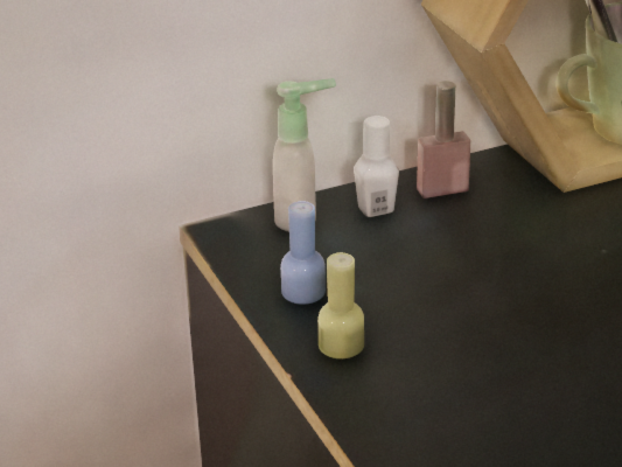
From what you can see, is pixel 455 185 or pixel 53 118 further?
pixel 455 185

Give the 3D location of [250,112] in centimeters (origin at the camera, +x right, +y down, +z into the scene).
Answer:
(-4.5, -8.9, 115.8)

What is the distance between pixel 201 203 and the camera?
1.179 metres

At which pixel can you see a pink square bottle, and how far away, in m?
(440, 171), 1.181 m

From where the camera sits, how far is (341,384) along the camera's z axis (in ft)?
3.285

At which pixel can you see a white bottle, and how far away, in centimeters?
[372,195], 115.9 centimeters

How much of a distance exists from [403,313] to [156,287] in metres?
0.224

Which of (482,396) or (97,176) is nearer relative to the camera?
(482,396)

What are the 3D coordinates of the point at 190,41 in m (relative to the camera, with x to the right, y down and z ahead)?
(-0.084, -0.135, 1.109)

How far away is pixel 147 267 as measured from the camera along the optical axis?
1.187m

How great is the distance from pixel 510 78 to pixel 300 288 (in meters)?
0.216

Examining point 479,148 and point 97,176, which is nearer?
point 97,176

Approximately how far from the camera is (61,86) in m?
1.084

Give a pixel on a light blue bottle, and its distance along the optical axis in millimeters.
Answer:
(299, 278), 1063 millimeters

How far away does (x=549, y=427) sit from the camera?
96.2 centimetres

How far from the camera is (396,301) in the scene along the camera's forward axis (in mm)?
1078

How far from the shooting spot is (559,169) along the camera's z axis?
46.52 inches

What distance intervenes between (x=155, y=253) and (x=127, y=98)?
13.3cm

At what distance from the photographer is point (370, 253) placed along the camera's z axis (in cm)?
112.9

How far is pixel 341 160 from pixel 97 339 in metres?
0.231
